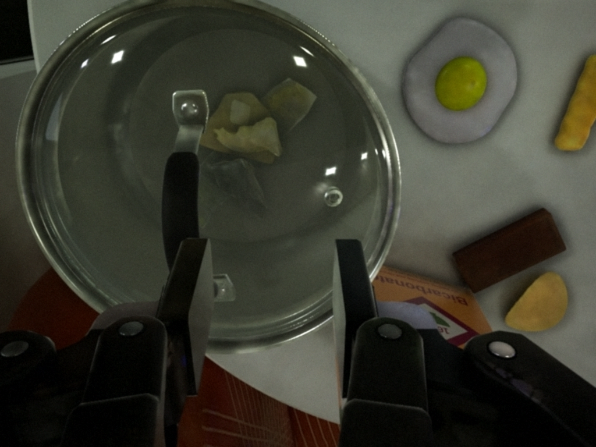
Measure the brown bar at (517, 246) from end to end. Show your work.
Actual size ~ 6.7 cm
Edges: (462, 274), (556, 227)
Size in the image = sqrt((556 - 462)**2 + (274 - 227)**2) = 105 px
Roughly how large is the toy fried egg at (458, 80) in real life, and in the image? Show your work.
Actual size ~ 6.5 cm
Edges: (423, 44), (497, 119)
Size in the image = sqrt((497 - 423)**2 + (119 - 44)**2) = 105 px
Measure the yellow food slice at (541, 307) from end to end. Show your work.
Actual size ~ 4.7 cm
Edges: (522, 330), (563, 281)
Size in the image = sqrt((563 - 522)**2 + (330 - 281)**2) = 64 px
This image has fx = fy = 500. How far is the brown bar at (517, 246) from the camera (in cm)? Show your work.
Depth = focal length * actual size / size in the image = 500 * 6.7 / 105 = 31.9 cm
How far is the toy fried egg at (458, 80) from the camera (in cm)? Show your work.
Depth = focal length * actual size / size in the image = 500 * 6.5 / 105 = 31.0 cm
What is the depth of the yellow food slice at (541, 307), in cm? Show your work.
Depth = focal length * actual size / size in the image = 500 * 4.7 / 64 = 36.7 cm
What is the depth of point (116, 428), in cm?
6.4
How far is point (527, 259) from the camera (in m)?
0.337
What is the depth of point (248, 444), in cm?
52.6
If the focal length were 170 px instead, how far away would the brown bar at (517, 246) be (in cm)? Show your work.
Depth = focal length * actual size / size in the image = 170 * 6.7 / 105 = 10.8 cm
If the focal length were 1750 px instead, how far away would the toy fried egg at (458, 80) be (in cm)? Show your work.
Depth = focal length * actual size / size in the image = 1750 * 6.5 / 105 = 108.3 cm
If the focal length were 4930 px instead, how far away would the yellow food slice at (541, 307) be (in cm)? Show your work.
Depth = focal length * actual size / size in the image = 4930 * 4.7 / 64 = 362.0 cm
